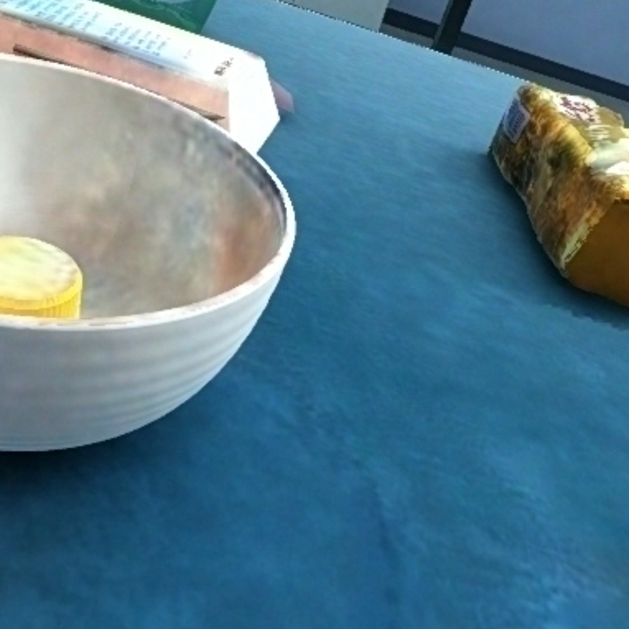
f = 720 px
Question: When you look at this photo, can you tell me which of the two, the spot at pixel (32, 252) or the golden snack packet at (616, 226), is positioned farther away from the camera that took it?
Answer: The golden snack packet at (616, 226)

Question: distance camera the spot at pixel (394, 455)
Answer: Around 200 millimeters

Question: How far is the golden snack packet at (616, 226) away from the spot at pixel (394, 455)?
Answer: Around 163 millimeters

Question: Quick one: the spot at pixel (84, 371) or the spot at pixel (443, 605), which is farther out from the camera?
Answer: The spot at pixel (443, 605)

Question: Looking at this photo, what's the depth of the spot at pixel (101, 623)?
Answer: Around 134 millimeters

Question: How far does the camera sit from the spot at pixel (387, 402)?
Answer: Around 218 millimeters

